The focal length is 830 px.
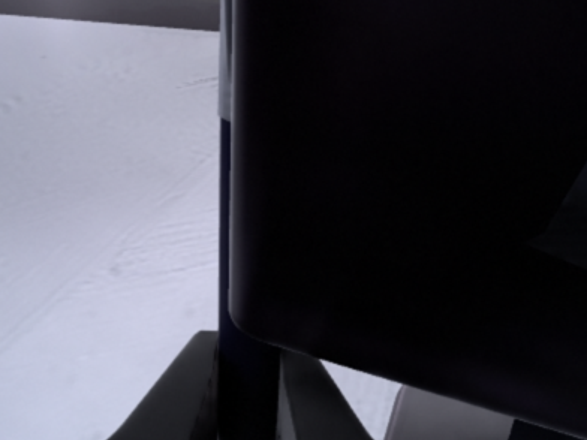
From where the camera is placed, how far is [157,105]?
0.655 metres

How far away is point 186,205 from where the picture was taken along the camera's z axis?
0.545 meters

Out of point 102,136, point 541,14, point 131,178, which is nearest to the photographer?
point 541,14

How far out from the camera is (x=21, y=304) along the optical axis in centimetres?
45.8

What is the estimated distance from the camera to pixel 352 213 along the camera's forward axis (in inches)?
2.73

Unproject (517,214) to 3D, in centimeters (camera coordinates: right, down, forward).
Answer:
(1.7, 0.0, 6.3)

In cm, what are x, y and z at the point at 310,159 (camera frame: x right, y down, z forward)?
(0.1, -0.5, 6.6)

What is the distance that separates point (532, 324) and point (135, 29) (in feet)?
2.448

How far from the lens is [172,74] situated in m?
0.702

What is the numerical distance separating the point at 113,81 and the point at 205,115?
95 millimetres

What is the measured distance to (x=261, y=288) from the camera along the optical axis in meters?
0.081

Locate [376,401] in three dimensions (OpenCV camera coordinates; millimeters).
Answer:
(41, 91, 414)

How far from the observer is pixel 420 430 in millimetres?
129

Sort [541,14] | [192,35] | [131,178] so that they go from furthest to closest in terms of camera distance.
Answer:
[192,35] → [131,178] → [541,14]

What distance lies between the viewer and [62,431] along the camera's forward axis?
0.389 metres

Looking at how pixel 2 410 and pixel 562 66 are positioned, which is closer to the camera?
pixel 562 66

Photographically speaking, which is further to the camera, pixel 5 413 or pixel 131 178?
pixel 131 178

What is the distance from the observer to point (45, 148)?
592mm

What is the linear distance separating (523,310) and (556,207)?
0.013m

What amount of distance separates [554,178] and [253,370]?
5.6 centimetres

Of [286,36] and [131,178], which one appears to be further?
[131,178]

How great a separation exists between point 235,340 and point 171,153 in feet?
1.657

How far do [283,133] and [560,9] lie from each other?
0.077 ft
